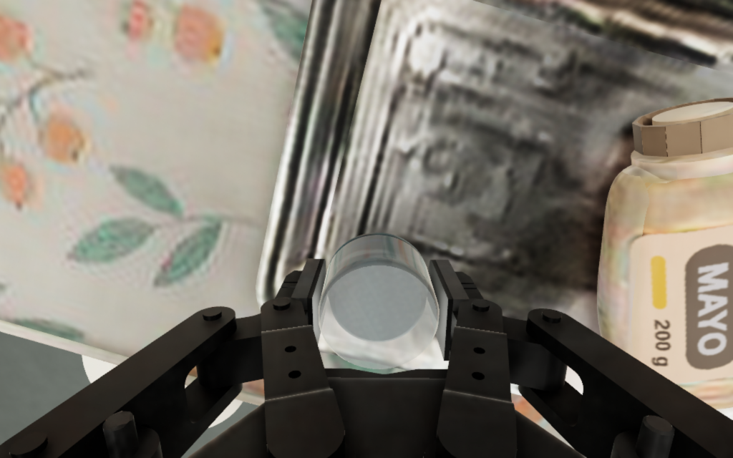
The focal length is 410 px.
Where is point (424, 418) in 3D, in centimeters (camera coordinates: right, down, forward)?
(1.1, 3.6, 7.7)

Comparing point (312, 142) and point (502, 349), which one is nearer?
point (502, 349)

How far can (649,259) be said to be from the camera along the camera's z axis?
15.5 cm

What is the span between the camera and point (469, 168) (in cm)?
18.0

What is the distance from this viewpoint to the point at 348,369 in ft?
0.306

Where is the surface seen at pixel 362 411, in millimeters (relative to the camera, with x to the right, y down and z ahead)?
(-1, 36, 79)

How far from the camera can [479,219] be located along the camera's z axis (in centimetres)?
18.7

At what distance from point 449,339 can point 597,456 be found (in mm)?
48

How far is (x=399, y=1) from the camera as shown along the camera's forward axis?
0.159 meters

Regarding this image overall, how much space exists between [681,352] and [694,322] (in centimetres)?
1.4

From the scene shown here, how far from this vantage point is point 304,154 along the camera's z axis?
0.164 metres

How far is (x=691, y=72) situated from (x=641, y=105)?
0.022 m

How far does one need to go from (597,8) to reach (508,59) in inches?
1.40

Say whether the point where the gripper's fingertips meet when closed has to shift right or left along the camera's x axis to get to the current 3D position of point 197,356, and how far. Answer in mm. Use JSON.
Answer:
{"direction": "left", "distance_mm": 45}

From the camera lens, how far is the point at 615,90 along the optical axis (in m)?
0.168

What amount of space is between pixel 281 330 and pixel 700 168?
0.487 ft

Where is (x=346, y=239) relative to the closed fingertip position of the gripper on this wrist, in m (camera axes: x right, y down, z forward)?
(-0.014, -0.018, 0.032)

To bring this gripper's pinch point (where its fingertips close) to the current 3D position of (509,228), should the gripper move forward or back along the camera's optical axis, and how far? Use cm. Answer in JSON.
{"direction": "forward", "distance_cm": 2.9}

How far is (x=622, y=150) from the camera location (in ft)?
0.579

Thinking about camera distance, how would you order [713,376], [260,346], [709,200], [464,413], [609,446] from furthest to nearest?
1. [713,376]
2. [709,200]
3. [260,346]
4. [609,446]
5. [464,413]

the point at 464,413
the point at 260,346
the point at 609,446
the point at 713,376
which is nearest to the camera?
the point at 464,413

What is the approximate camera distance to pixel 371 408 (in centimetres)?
8.0

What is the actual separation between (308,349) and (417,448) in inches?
1.20

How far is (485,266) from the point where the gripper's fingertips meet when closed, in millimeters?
64

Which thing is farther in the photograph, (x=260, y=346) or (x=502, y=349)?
(x=260, y=346)

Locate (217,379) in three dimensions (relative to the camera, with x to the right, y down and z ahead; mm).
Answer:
(-41, 41, 112)

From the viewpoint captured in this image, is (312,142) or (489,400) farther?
(312,142)
